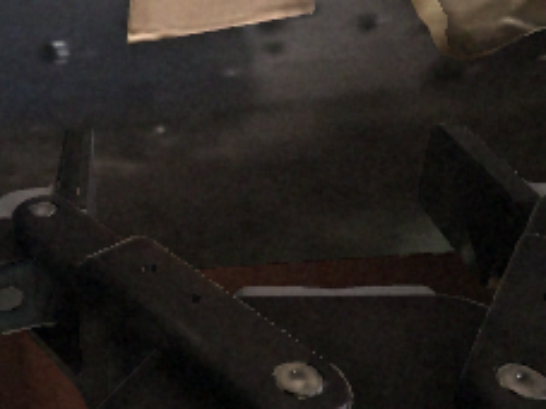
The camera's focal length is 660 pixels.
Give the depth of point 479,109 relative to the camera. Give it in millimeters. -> 304
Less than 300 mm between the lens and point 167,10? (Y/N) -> Y
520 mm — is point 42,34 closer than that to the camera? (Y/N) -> Y
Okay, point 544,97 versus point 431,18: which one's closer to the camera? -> point 431,18
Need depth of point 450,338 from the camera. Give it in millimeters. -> 100
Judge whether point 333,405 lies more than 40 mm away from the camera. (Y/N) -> Y
